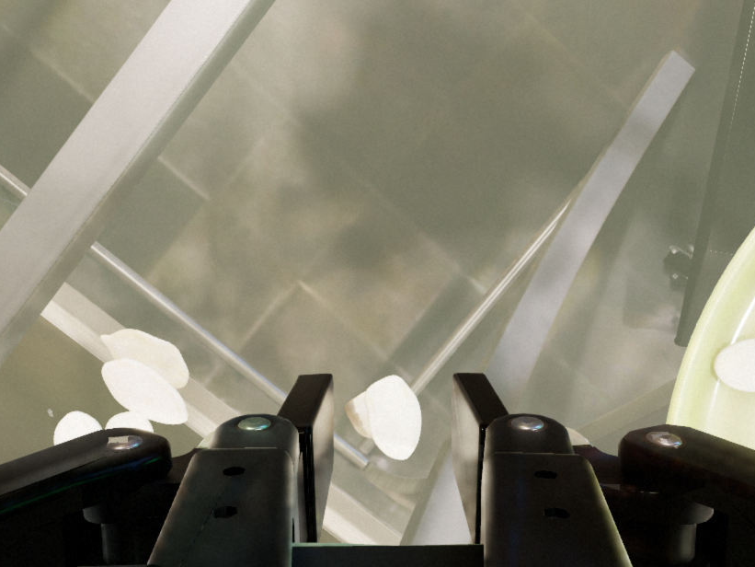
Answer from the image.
Q1. The seed near (394, 399), length end to end? No need to be exact.
A1. 2 centimetres

